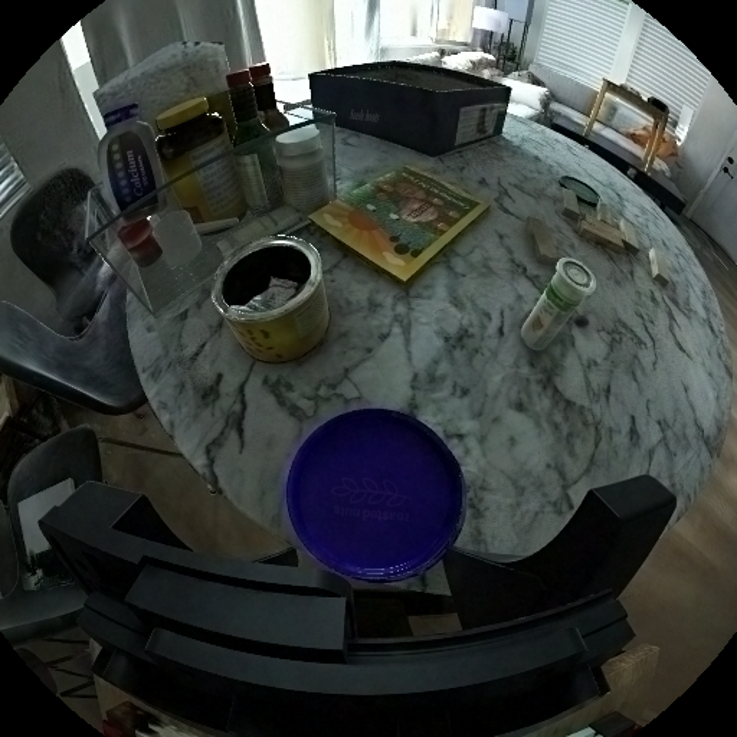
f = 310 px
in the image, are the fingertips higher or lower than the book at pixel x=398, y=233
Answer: lower
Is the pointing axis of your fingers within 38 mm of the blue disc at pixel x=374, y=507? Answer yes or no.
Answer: yes
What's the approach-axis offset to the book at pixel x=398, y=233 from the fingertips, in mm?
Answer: 229
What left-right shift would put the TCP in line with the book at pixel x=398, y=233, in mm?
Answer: right by 30
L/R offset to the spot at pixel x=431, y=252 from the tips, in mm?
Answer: right by 62
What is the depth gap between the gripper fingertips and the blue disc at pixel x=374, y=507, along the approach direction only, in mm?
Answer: 10
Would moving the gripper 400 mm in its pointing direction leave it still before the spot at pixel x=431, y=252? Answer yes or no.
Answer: no
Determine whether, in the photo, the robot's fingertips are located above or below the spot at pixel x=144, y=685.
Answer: above
